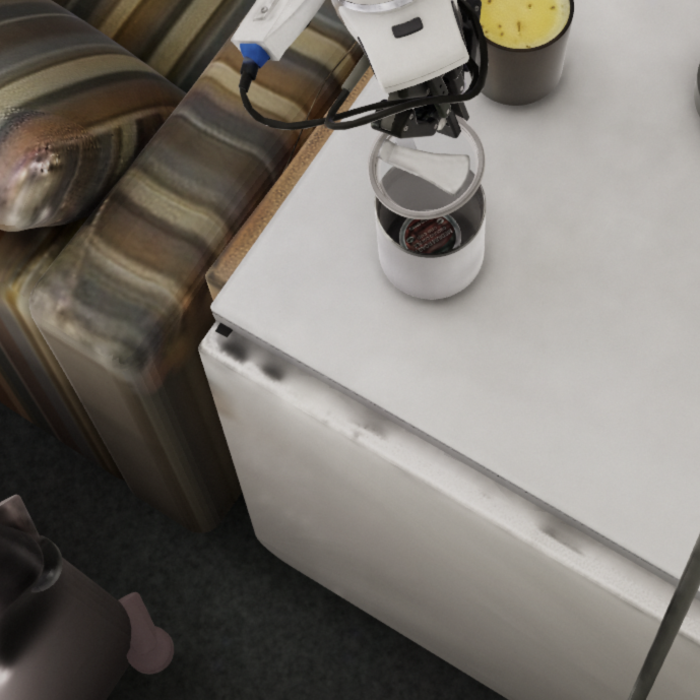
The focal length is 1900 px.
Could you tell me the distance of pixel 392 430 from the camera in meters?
1.569

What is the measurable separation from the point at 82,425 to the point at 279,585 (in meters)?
0.335

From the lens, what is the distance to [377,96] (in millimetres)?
1646

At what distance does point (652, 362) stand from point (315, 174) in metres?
0.329

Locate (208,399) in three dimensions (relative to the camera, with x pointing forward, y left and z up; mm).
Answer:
(1862, 138, -49)

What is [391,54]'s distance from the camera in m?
1.277

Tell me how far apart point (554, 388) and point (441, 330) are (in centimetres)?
10.5

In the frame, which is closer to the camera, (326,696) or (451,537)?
(451,537)

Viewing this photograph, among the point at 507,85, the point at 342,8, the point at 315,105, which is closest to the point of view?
the point at 342,8

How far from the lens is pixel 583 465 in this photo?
1.519 metres

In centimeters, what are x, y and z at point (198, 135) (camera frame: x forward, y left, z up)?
(169.6, 13.5, 19.2)

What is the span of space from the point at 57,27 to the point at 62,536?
701mm

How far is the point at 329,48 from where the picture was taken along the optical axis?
5.656 feet

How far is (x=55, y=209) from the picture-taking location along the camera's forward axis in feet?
5.326

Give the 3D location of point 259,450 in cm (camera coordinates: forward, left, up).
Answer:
(177.9, 8.4, -9.4)

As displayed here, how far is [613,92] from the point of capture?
1635mm

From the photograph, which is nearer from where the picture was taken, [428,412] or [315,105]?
[428,412]

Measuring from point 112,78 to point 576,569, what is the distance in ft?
2.027

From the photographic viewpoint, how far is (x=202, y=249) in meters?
1.660

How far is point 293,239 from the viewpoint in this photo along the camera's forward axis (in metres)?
1.602

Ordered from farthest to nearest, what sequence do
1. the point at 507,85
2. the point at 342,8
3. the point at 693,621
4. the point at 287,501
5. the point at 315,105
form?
the point at 287,501, the point at 315,105, the point at 507,85, the point at 693,621, the point at 342,8

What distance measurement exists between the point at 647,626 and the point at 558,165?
15.49 inches
